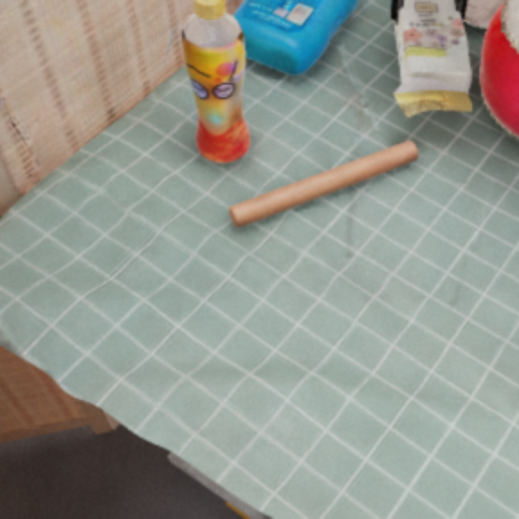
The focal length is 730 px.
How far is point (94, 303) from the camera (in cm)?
74.6
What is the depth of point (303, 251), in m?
0.818
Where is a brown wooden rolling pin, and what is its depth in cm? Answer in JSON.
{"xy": [242, 215], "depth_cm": 81.5}
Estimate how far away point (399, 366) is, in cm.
74.6
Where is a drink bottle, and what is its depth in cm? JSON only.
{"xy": [213, 80], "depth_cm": 77.1}
